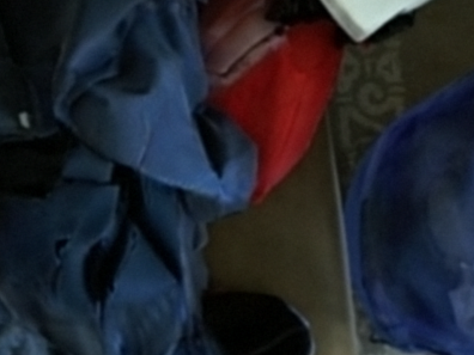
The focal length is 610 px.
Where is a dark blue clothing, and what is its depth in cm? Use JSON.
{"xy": [10, 209], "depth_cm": 39.8}
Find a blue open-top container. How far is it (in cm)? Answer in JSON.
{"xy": [451, 263], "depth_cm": 54.4}
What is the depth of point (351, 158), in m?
1.129
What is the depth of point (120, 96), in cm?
43.0
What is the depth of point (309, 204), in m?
0.676
